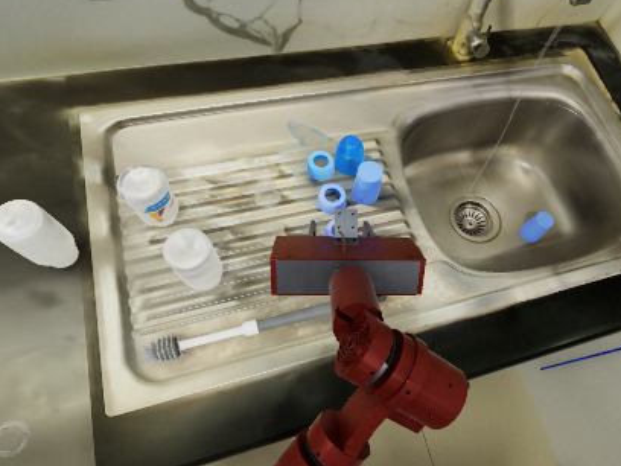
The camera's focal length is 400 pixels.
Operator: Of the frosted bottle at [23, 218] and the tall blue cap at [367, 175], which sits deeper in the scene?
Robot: The tall blue cap
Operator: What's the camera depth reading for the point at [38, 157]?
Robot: 651 millimeters
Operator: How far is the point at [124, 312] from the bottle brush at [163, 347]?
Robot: 82 millimeters
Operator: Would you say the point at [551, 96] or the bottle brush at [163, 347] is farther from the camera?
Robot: The point at [551, 96]
